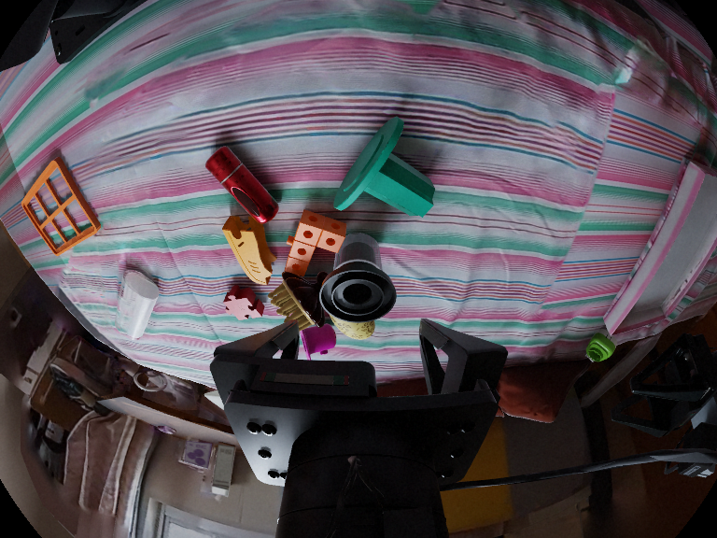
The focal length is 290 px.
distance camera to the rust brown cloth located at (546,380)	41.1 cm
extra camera distance the shallow box lid located at (678,262) compared to the teal flanged tube located at (376,166)	8.6 cm
distance from the black gray container located at (359,266) to the shallow box lid located at (678,262)	52.9 cm
the spot at (530,380) z distance from camera	41.0 cm
